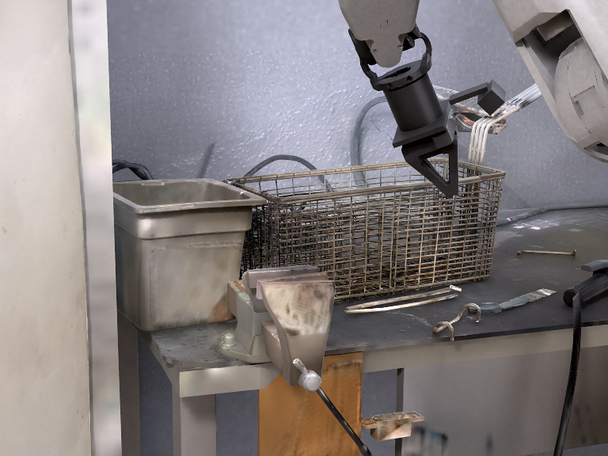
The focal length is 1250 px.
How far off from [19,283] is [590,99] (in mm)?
586

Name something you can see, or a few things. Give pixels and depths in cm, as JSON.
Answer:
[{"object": "grey cable", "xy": [535, 213], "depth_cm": 216.9}, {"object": "bench vice", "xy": [301, 296], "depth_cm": 133.4}, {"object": "scraper", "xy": [486, 309], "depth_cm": 160.1}, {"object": "black cable", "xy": [573, 373], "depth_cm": 152.8}]

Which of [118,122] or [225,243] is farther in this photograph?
[118,122]

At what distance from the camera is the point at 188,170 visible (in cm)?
202.0

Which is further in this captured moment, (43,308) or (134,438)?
(134,438)

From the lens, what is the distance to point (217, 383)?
1418mm

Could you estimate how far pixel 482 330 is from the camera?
153.8cm

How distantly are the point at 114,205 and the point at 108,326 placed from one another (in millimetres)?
216

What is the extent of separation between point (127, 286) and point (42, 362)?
265mm

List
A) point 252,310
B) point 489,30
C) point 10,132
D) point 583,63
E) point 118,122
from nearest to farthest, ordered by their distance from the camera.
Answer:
point 583,63 < point 10,132 < point 252,310 < point 118,122 < point 489,30

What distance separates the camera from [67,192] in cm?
132.2

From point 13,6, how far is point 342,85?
0.924 meters

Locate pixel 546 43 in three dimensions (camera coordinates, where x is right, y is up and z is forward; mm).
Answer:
(220, 168, 1137)

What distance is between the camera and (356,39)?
1456mm

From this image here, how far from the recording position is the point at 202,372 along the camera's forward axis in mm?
1409

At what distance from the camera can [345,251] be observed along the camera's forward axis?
1.621 m

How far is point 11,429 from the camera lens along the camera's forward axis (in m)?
1.263

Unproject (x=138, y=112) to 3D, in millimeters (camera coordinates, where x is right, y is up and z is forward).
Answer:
(-261, 183, 1975)
